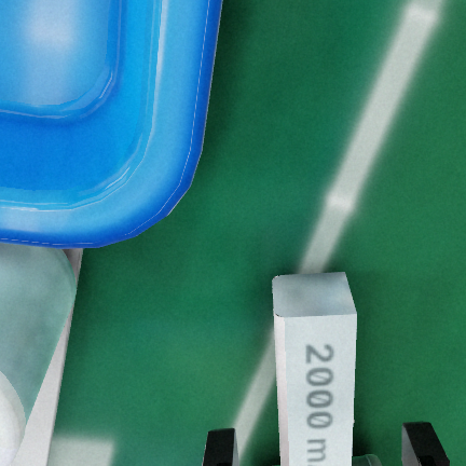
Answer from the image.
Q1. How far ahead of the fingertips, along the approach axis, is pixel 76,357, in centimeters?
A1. 4.8 cm.

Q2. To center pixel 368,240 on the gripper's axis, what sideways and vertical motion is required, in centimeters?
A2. 2.0 cm right, 5.2 cm up.

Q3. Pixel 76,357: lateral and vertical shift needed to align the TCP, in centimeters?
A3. 8.9 cm left, 0.3 cm up.

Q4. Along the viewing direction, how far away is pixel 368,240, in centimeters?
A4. 19.8 cm.

